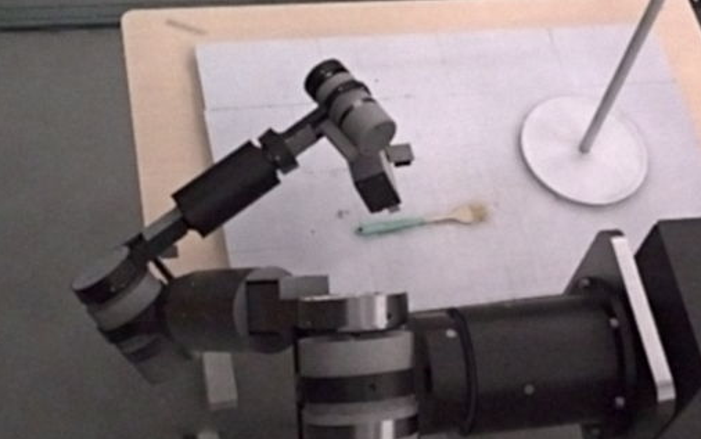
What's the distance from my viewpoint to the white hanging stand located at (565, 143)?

The depth is 186 cm.

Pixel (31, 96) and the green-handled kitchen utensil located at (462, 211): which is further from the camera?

That's pixel (31, 96).

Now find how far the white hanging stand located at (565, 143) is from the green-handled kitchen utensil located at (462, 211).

I get 22 cm.

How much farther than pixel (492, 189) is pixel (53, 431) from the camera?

37 cm, approximately.

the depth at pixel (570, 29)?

It's about 201 cm away.

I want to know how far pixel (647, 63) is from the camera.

The camera is 199 cm from pixel (647, 63).

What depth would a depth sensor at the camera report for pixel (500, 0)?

205 cm, roughly.

